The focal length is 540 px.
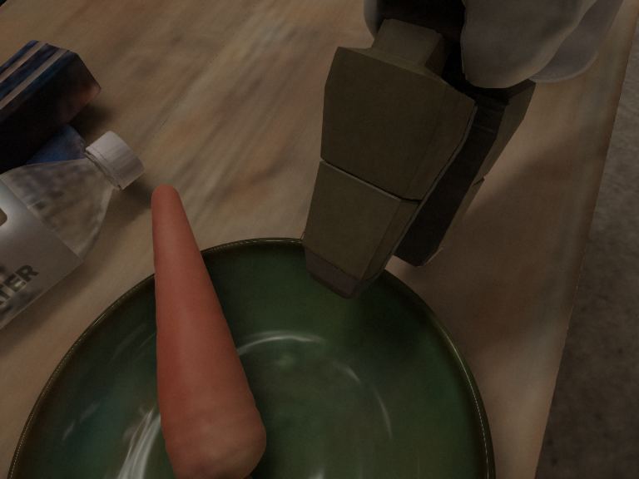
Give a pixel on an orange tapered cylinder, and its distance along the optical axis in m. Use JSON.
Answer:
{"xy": [205, 440], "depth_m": 0.208}

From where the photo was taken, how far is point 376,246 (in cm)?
19.7

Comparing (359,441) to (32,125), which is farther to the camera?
(32,125)

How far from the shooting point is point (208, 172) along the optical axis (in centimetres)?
36.1

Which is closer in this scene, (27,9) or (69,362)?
(69,362)

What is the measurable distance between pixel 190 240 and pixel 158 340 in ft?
0.161

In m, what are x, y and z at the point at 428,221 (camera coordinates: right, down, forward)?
(0.049, -0.008, 0.242)

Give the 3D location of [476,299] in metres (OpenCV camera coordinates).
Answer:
(0.079, 0.030, 0.270)

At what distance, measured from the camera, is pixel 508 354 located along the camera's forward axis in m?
0.251

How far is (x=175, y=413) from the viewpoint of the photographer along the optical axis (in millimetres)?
214

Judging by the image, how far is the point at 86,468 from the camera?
0.798 feet

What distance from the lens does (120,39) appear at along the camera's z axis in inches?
18.86

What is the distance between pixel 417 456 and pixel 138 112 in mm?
324

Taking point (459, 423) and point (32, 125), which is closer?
point (459, 423)

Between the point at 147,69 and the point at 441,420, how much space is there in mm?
366

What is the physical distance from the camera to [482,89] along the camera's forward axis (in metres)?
0.209

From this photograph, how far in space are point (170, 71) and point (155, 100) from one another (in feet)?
0.112

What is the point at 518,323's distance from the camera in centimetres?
25.8
